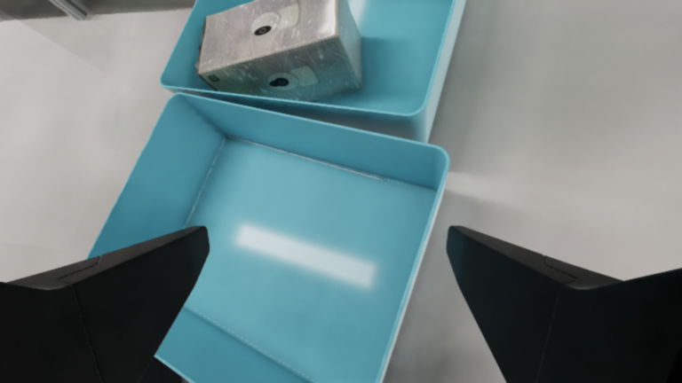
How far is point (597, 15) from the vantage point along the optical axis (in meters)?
0.32

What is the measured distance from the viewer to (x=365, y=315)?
308 mm

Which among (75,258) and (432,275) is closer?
(432,275)

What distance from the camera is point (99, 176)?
501mm

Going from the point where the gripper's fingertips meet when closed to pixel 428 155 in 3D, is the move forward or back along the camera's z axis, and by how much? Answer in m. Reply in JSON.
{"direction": "forward", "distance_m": 0.141}

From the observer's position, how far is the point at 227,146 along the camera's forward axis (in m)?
0.43

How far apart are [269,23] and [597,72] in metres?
0.34

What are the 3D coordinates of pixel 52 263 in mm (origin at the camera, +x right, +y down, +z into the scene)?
(-438, 110, 477)

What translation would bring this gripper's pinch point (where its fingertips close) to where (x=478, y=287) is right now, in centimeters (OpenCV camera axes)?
(4.5, 1.0, -2.3)

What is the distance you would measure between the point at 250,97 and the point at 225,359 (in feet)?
0.83

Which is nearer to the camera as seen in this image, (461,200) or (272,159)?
(461,200)

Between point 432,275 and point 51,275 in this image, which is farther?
point 432,275

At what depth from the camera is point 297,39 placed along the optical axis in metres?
0.32

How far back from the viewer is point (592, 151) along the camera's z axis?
0.29 m

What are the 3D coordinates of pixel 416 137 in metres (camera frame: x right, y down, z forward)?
(0.072, -0.051, 0.299)

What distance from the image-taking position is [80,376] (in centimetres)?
6.4

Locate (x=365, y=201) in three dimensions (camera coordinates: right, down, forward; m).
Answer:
(0.027, 0.011, 0.342)

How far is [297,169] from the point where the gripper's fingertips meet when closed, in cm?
27.5

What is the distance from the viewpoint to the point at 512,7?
0.36m

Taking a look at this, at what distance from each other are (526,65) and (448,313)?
268mm

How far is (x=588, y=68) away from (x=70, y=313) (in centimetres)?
41.5

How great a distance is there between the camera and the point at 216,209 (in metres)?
0.40

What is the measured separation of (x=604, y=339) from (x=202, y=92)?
1.235ft

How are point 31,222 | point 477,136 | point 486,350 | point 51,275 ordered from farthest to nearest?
point 31,222 > point 477,136 > point 486,350 > point 51,275

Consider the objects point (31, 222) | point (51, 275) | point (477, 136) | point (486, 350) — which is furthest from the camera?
point (31, 222)

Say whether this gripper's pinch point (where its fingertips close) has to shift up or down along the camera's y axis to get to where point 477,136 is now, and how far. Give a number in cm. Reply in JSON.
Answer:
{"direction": "up", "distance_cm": 7.6}

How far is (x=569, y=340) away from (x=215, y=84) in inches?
15.60
